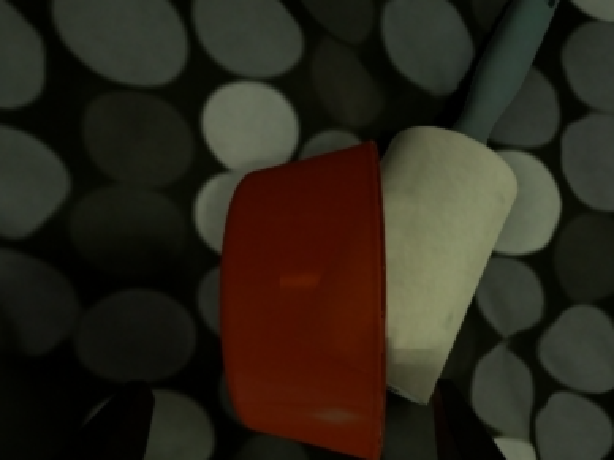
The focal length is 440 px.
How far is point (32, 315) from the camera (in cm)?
15.4
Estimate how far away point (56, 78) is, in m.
0.16
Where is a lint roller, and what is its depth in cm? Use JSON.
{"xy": [469, 203], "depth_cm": 16.9}
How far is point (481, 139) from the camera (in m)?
0.20
